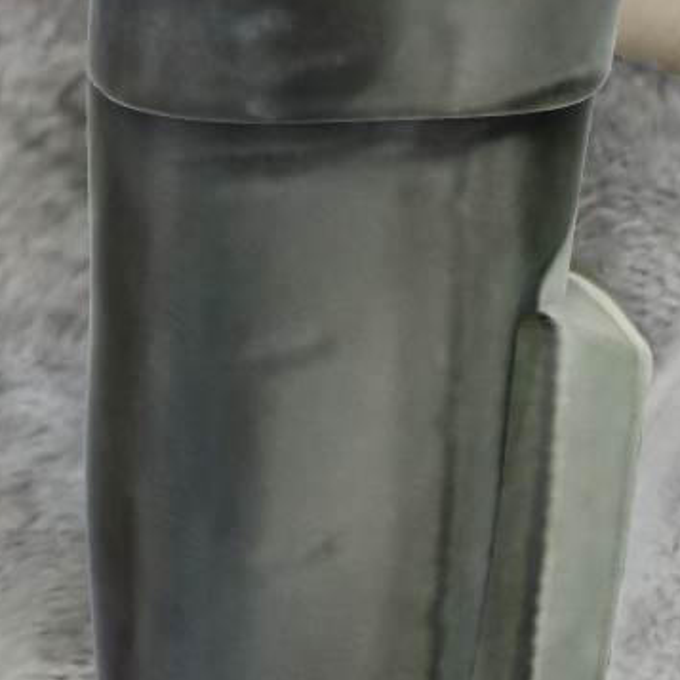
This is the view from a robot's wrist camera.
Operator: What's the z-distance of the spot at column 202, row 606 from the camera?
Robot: Approximately 14.4 centimeters.
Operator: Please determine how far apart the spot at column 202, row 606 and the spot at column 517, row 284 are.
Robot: approx 4.4 centimeters
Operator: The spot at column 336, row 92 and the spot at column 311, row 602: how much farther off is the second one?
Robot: 2.5 centimeters, approximately.
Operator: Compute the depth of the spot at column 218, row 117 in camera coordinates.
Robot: Looks like 12.1 centimeters.
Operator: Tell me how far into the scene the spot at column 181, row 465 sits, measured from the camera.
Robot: I'd say 13.8 centimeters.
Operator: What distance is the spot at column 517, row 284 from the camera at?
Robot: The depth is 13.7 centimeters.
